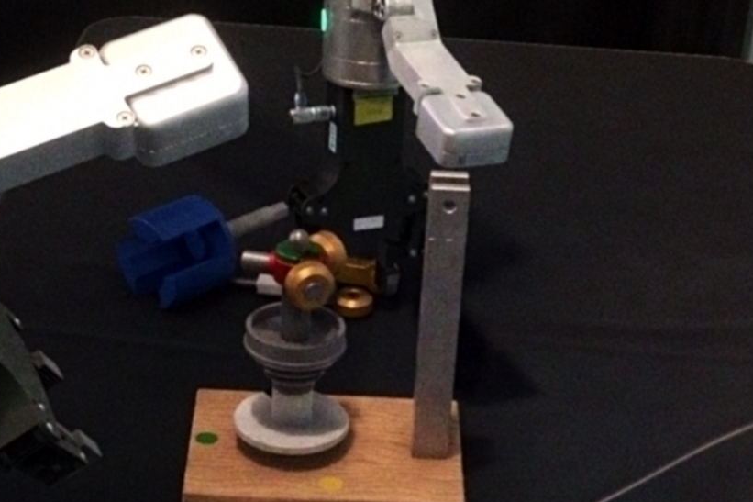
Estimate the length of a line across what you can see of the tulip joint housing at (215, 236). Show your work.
True span ≈ 12.2 cm
Edge pixels: (123, 272), (287, 209)
Span in the image = √((287 - 123)² + (272 - 209)²) = 176 px
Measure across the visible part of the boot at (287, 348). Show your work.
True span ≈ 5.4 cm
Edge pixels: (244, 344), (343, 354)
Span in the image = √((343 - 244)² + (354 - 344)²) = 100 px
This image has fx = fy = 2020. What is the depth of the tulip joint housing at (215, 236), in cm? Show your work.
Depth = focal length × true span / span in the image = 2020 × 12.2 / 176 = 140.0 cm
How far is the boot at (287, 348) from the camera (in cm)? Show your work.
Depth = focal length × true span / span in the image = 2020 × 5.4 / 100 = 109.1 cm
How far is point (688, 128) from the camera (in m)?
1.622
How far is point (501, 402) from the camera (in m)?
1.222
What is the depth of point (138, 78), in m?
0.686
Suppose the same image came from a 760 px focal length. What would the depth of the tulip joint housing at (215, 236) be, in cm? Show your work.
Depth = focal length × true span / span in the image = 760 × 12.2 / 176 = 52.7 cm
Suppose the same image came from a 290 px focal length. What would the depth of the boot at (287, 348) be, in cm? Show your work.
Depth = focal length × true span / span in the image = 290 × 5.4 / 100 = 15.7 cm
